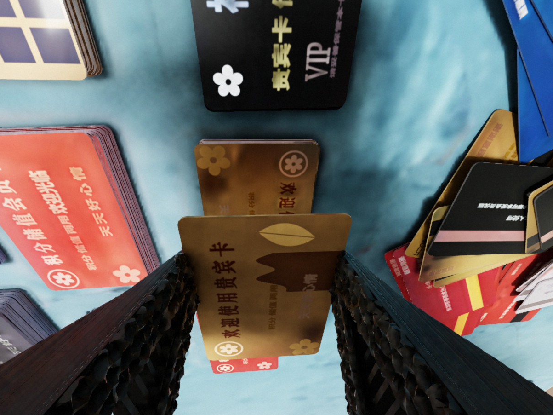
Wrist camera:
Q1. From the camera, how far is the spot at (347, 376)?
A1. 82mm, roughly.

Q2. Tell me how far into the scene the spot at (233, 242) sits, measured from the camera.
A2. I'd say 81mm.

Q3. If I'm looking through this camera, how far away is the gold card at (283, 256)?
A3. That's 87mm.

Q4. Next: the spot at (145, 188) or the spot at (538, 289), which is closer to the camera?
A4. The spot at (145, 188) is in front.

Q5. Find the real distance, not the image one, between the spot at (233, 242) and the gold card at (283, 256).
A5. It comes to 18mm.

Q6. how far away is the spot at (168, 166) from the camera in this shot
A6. 118mm.

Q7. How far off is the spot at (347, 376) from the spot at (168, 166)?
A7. Best guess: 109mm.

